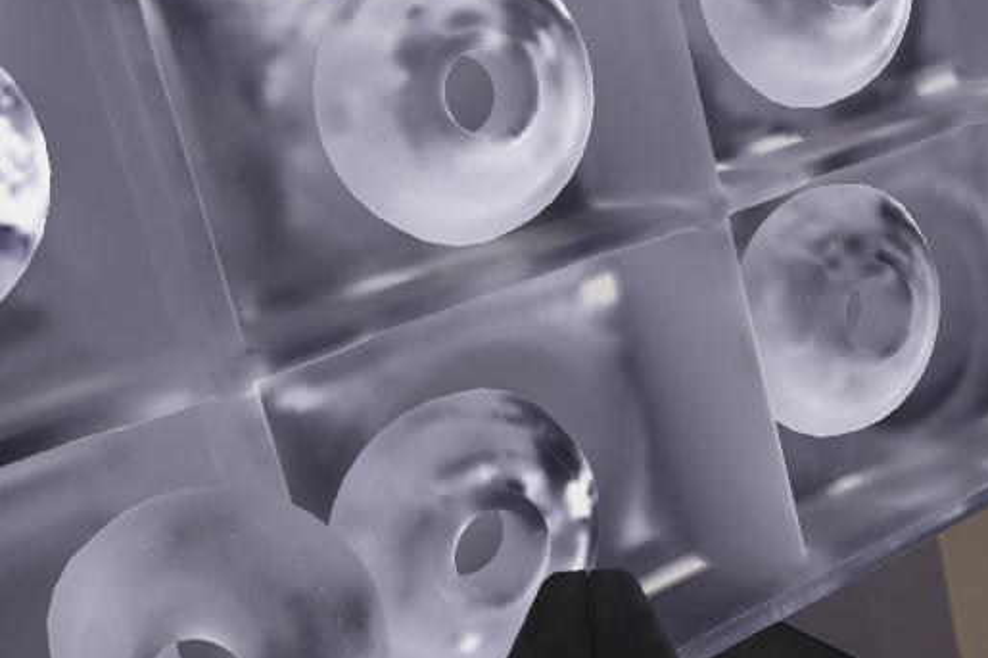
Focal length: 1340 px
1. How far forward of the tool tip is pixel (551, 307), along the tool axis? Answer in centimetres. Just the number.
8.0
2. Which side of the fingers is pixel (551, 307) on, and how far over? Answer in centimetres.
0.3 to the left
